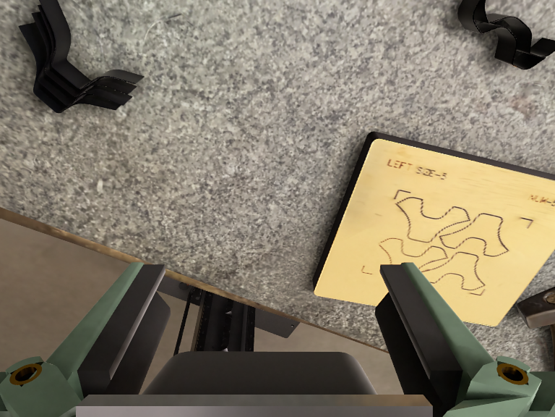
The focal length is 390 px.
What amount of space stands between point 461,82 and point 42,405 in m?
0.320

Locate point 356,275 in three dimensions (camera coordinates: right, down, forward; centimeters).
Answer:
(7.5, 6.3, 37.1)

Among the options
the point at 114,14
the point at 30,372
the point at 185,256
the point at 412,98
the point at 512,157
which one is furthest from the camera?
the point at 185,256

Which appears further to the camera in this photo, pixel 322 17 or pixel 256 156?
pixel 256 156

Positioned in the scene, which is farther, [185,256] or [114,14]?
[185,256]

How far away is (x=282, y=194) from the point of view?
0.346 meters

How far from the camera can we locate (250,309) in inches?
40.17

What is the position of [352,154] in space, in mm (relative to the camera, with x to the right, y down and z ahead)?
(63, -45, 327)

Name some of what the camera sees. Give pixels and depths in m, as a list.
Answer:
- bent black strip (504, 54): 0.277 m

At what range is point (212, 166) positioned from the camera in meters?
0.331

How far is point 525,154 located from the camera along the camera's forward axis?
1.084 ft

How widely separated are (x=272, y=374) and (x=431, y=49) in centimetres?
30.2

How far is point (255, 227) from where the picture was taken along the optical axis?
363mm

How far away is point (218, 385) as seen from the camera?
0.037 m

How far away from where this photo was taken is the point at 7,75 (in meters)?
0.290

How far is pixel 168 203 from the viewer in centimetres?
34.9

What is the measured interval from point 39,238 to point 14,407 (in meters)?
1.654

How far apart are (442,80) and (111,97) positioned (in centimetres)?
24.6
